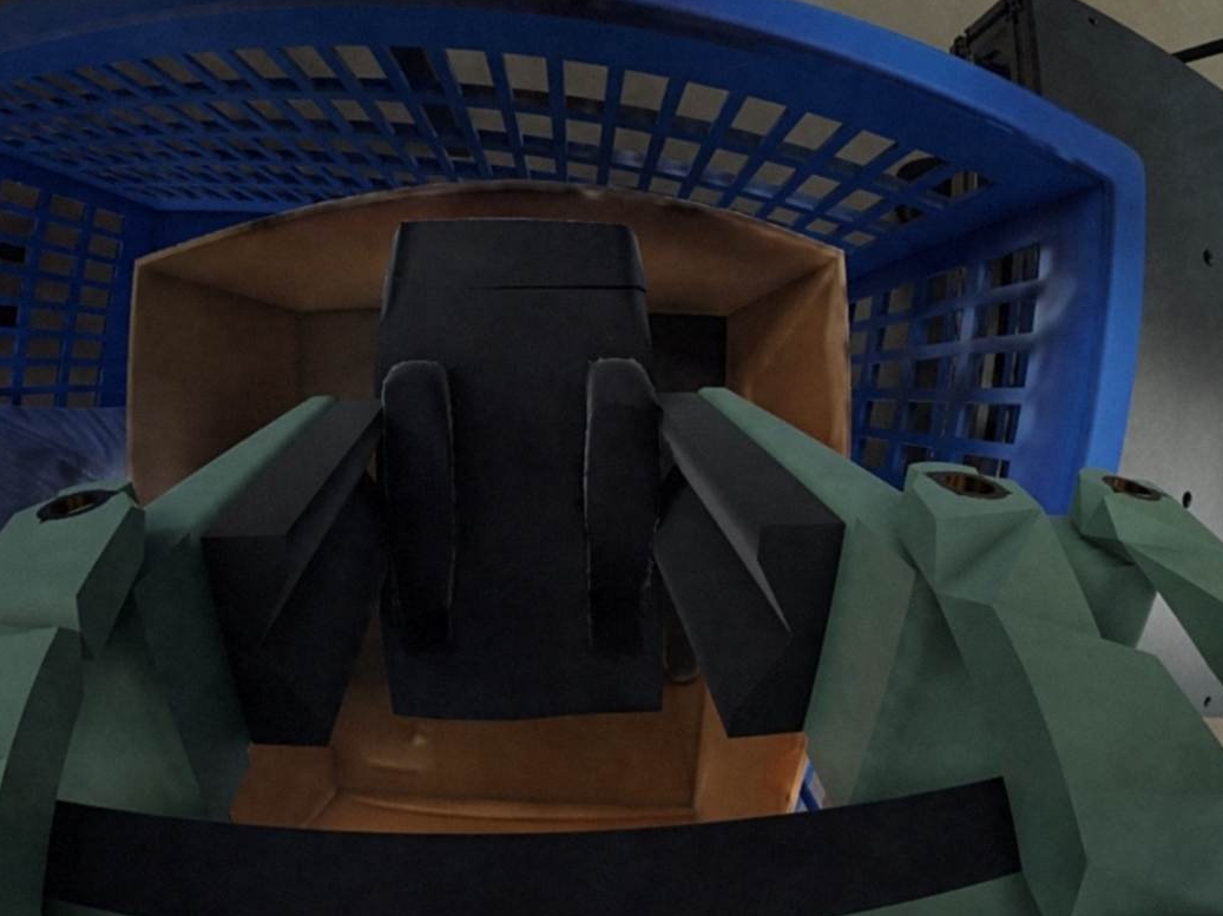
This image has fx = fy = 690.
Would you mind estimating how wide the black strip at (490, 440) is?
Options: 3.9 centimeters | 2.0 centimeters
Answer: 3.9 centimeters
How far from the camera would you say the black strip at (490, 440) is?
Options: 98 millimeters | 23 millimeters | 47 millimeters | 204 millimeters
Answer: 98 millimeters
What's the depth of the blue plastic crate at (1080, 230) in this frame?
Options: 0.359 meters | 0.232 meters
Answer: 0.232 meters
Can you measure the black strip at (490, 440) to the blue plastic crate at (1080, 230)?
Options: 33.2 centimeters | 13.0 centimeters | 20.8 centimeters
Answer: 33.2 centimeters
